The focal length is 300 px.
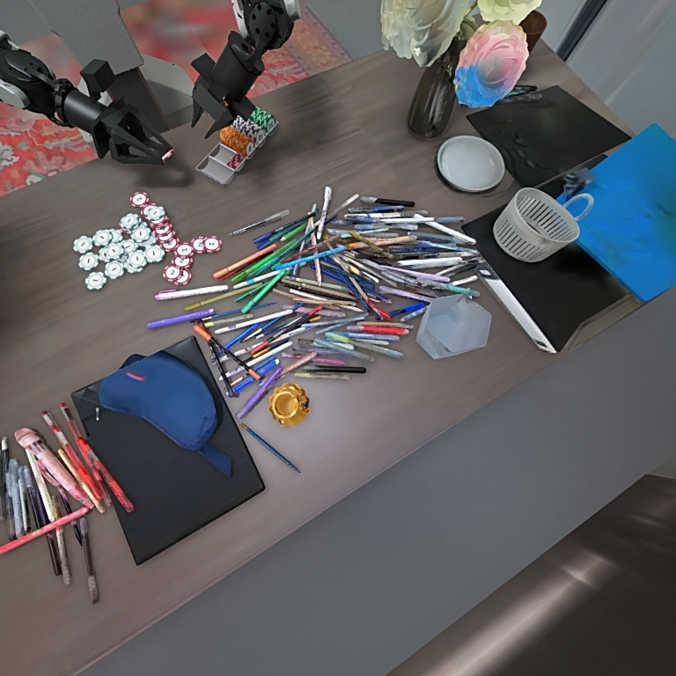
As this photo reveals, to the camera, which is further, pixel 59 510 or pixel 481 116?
pixel 481 116

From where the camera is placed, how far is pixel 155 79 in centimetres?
111.5

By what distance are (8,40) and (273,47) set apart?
1.481 feet

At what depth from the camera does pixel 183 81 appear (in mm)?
1204

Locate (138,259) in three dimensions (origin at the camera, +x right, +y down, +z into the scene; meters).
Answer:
(-0.403, -0.159, 0.599)

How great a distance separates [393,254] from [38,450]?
2.379 ft

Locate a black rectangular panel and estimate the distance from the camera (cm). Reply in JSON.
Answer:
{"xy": [575, 290], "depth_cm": 62.6}

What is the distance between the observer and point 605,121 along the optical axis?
2.457 ft

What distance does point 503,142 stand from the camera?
719 millimetres

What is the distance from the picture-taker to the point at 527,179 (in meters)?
0.694

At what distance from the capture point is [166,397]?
518 mm

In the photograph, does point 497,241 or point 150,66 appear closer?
point 497,241

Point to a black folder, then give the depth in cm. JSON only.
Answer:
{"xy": [546, 148], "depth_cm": 72.0}

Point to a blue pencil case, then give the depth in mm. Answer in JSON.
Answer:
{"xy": [182, 390], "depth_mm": 514}

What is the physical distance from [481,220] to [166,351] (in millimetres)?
708

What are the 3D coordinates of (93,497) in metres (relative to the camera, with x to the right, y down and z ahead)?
(-0.407, 0.266, 0.493)

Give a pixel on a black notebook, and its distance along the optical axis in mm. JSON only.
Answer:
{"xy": [127, 448], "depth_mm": 508}

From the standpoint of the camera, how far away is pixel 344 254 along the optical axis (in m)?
0.626

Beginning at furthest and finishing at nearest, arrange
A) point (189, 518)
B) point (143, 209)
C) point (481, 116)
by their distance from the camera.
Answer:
point (481, 116)
point (143, 209)
point (189, 518)

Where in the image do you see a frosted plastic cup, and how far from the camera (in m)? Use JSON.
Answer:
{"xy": [459, 312], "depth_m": 0.566}

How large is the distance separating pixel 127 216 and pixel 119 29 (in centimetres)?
63.7

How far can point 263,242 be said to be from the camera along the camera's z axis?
619 mm
